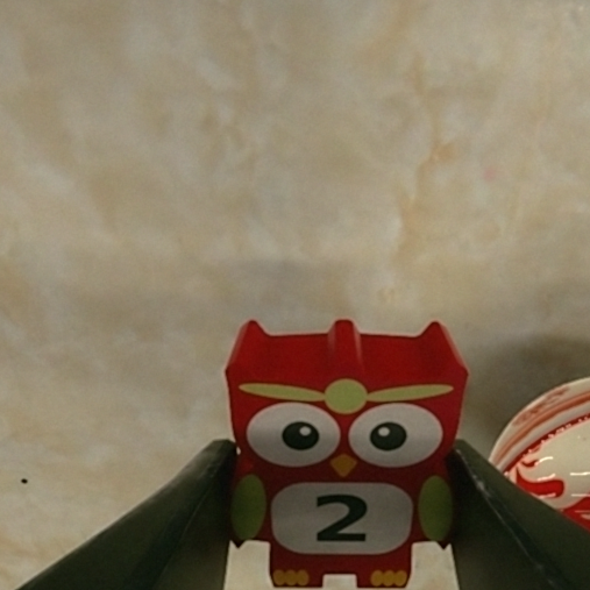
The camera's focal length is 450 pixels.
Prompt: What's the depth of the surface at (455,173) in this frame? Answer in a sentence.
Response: In camera coordinates, the surface at (455,173) has a depth of 17.8 cm.

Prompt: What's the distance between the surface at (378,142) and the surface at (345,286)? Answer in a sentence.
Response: The estimated distance from the surface at (345,286) to the surface at (378,142) is 6.2 cm.

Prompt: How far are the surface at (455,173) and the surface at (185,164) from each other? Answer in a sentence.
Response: The Euclidean distance from the surface at (455,173) to the surface at (185,164) measures 11.0 cm.

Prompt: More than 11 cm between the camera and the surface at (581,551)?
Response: No.

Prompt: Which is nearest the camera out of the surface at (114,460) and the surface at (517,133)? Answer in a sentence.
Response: Checking the surface at (114,460) against the surface at (517,133), the one with less depth is the surface at (517,133).

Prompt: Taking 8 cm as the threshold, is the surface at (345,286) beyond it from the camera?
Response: Yes.

